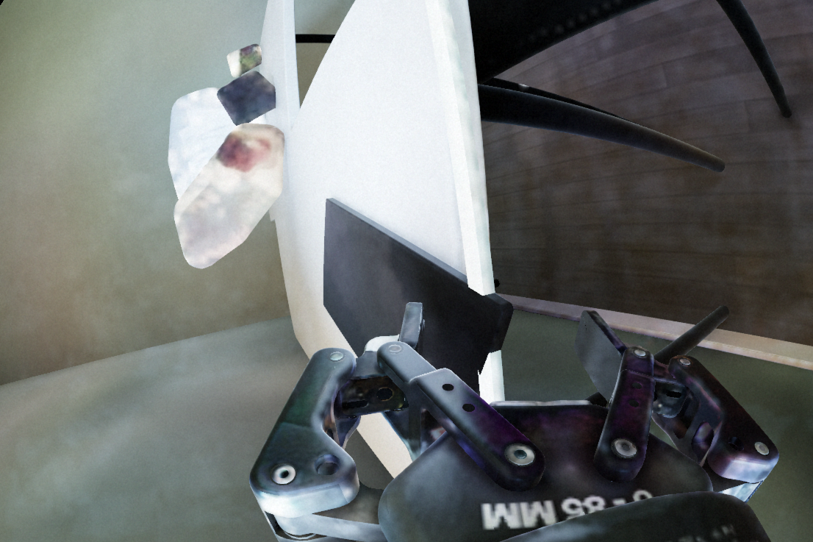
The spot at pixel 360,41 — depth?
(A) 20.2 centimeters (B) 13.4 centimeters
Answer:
A
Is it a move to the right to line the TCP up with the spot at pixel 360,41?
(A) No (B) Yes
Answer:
A
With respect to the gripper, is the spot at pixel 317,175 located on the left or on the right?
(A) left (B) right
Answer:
A
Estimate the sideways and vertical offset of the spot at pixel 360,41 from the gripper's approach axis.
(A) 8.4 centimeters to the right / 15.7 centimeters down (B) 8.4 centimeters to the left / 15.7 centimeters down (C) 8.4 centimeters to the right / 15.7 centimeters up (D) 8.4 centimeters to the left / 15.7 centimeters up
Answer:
D
